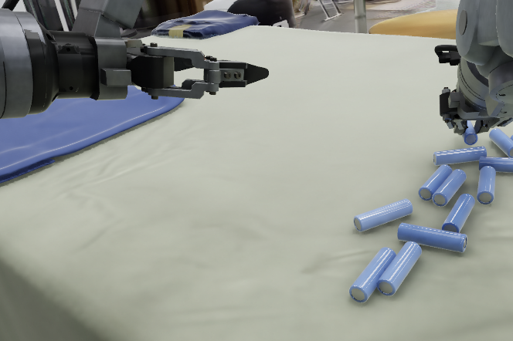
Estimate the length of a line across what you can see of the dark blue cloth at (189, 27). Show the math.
True span ≈ 30.3 cm
Opposite edges: (157, 36), (244, 14)
Apparent span = √((244 - 157)² + (36 - 14)²) = 90 px
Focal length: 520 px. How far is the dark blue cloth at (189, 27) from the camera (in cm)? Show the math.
Depth = focal length · true span / apparent span = 520 · 30.3 / 90 = 175.1 cm
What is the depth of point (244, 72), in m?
0.442
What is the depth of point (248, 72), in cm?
44.4
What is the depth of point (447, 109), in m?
0.595
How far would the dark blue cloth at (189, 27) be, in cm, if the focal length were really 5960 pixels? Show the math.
Depth = focal length · true span / apparent span = 5960 · 30.3 / 90 = 2006.5 cm
